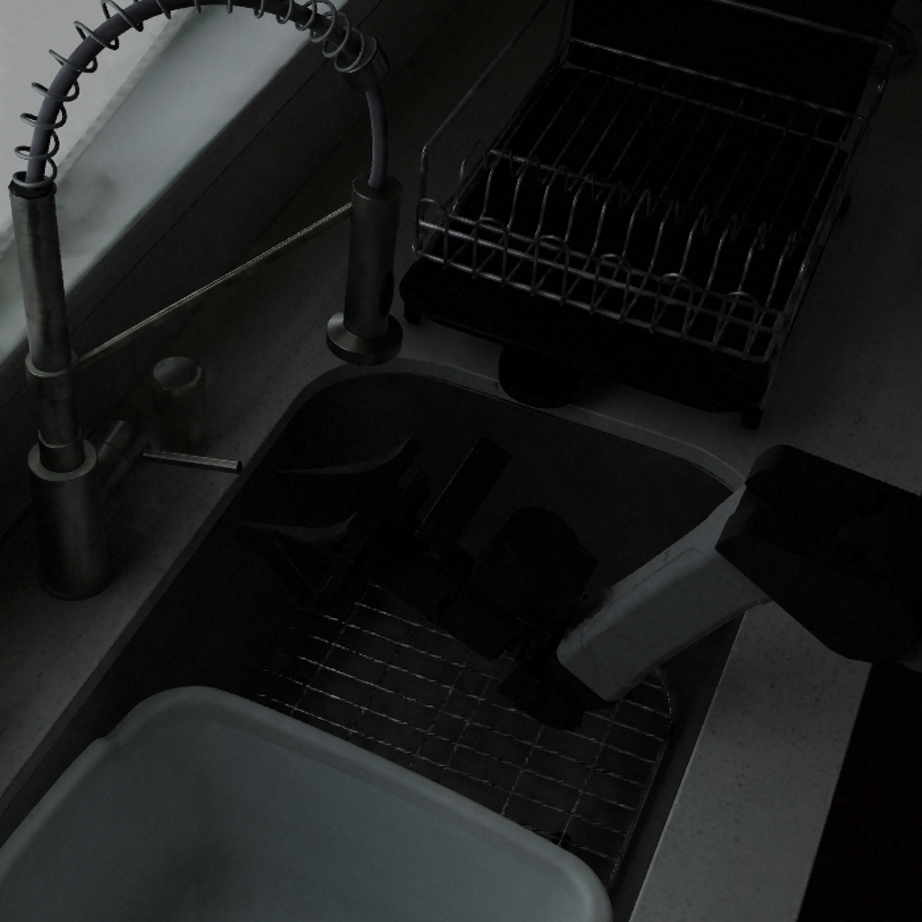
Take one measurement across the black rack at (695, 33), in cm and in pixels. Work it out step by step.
Real size ≈ 29.0 cm
Opposite edges: (573, 1), (869, 80)
Apparent size = √((869 - 573)² + (80 - 1)²) = 306 px
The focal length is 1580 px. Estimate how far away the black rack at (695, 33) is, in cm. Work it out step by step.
Distance from the camera = focal length · real size / apparent size = 1580 · 29.0 / 306 = 149.7 cm
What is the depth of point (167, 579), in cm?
116.8
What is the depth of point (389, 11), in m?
1.562
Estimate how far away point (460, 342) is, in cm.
136.5
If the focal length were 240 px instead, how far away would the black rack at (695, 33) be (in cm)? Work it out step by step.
Distance from the camera = focal length · real size / apparent size = 240 · 29.0 / 306 = 22.7 cm
